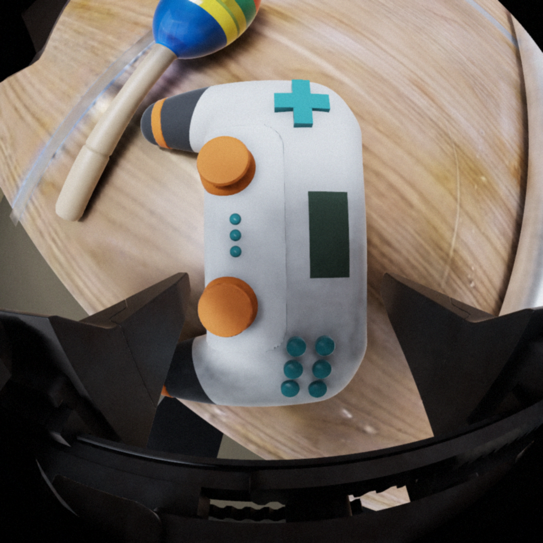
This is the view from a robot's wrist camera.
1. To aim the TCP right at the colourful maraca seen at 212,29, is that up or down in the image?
up
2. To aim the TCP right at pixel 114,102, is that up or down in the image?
up
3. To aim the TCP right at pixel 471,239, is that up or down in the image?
up
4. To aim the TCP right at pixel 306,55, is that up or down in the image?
up
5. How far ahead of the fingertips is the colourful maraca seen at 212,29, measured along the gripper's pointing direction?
roughly 4.4 cm
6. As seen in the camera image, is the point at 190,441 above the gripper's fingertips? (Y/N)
N
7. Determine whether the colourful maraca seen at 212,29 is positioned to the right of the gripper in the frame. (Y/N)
N
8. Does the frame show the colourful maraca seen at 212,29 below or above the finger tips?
above
